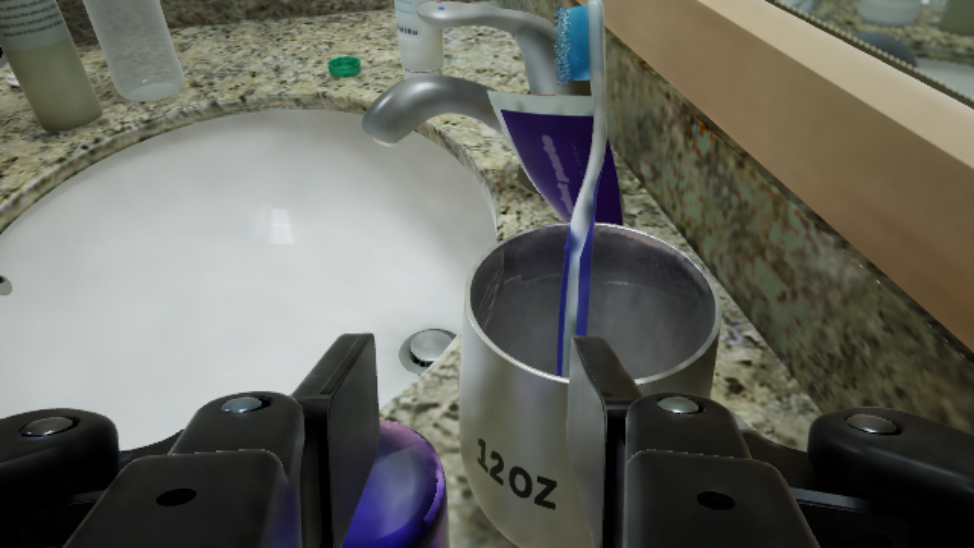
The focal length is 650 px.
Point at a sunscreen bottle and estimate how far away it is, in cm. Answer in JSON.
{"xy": [41, 44], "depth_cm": 51.5}
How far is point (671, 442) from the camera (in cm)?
6.3
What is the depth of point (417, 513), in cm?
13.9
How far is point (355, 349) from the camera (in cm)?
10.4
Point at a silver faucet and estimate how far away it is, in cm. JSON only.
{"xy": [417, 92], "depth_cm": 40.7}
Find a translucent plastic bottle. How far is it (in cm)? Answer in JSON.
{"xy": [116, 25], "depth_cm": 55.1}
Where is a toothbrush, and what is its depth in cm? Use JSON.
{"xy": [582, 54], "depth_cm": 21.1}
